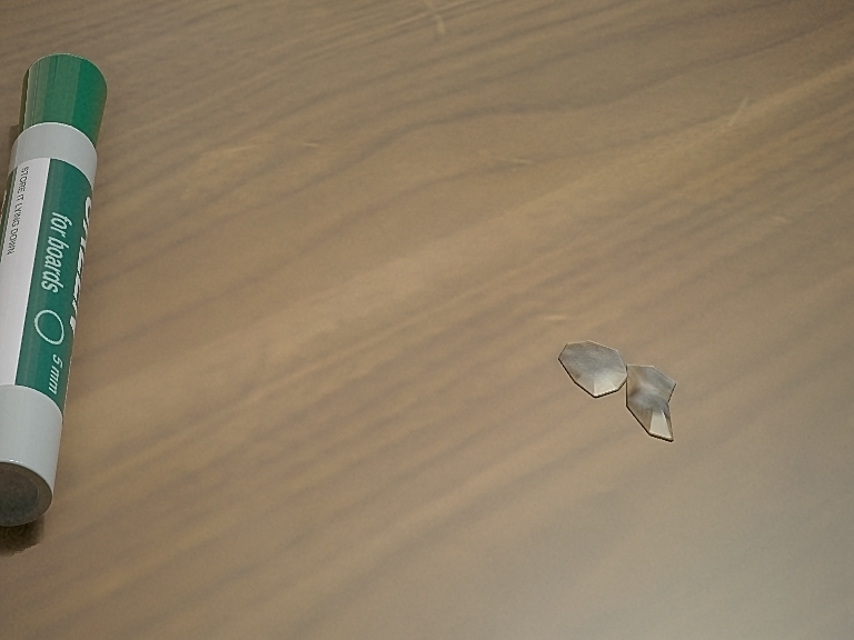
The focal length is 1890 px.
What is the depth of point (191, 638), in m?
0.319
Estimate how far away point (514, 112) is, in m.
0.440
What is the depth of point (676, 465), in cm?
36.2
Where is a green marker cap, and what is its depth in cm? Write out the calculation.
Pixel: (77, 99)
Opposite edges: (22, 91), (105, 105)
Size in pixels = √((105 − 22)² + (105 − 91)²) = 84 px
True size ≈ 1.8 cm
Distance from the camera = focal length × true size ÷ size in pixels = 1890 × 1.8 ÷ 84 = 40.5 cm
